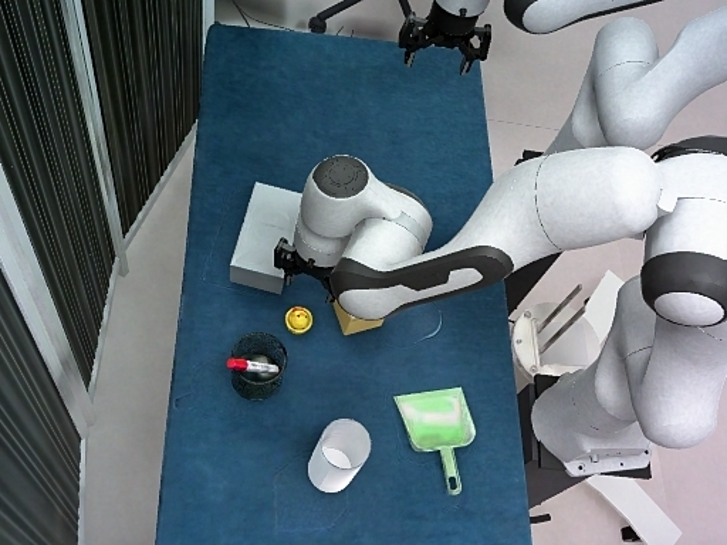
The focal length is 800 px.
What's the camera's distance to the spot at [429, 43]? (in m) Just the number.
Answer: 1.29
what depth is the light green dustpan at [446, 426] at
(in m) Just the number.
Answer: 1.39
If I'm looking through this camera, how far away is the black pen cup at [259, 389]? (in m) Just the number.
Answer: 1.36
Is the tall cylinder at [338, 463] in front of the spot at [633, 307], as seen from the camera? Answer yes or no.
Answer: No.
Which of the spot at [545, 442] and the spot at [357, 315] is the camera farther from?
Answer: spot at [545, 442]
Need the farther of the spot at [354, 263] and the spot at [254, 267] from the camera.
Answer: spot at [254, 267]
